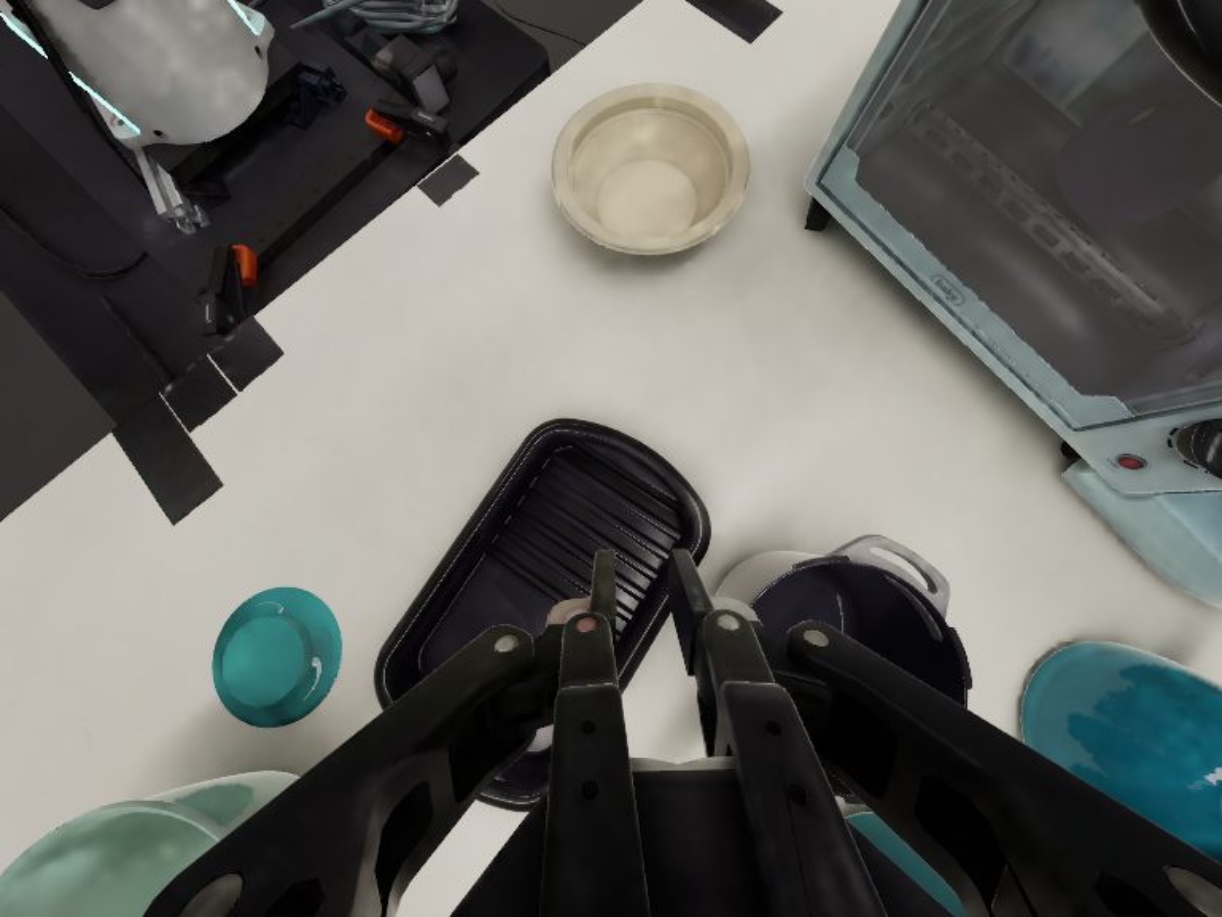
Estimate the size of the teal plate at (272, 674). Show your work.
Actual size ≈ 10.2 cm
Edge pixels: (213, 657), (342, 657)
Apparent size = 342 - 213 = 129 px
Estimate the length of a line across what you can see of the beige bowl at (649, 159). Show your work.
Actual size ≈ 15.8 cm
Edge pixels: (550, 168), (750, 168)
Apparent size = 750 - 550 = 200 px
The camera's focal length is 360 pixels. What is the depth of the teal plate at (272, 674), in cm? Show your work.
Depth = focal length × actual size / apparent size = 360 × 10.2 / 129 = 28.5 cm
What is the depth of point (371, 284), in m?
0.320
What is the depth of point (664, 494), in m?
0.258
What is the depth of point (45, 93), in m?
0.405
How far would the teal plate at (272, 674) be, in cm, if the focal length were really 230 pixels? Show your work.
Depth = focal length × actual size / apparent size = 230 × 10.2 / 129 = 18.2 cm
